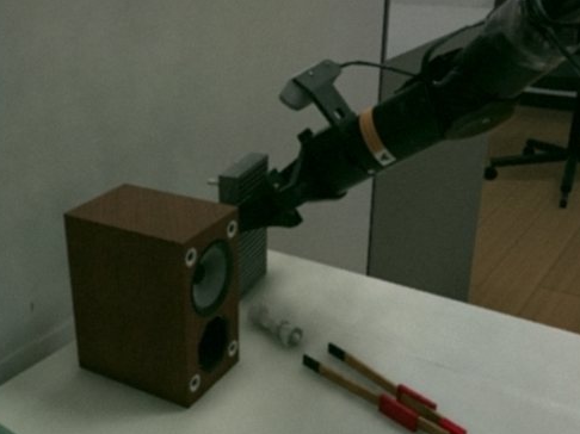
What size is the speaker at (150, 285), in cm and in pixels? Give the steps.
True size ≈ 17.7 cm
Opposite edges: (150, 188), (150, 394)
Size in the image = 394 - 188 = 206 px
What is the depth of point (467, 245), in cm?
212.0
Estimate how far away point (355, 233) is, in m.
1.311
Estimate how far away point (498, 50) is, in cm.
57.4
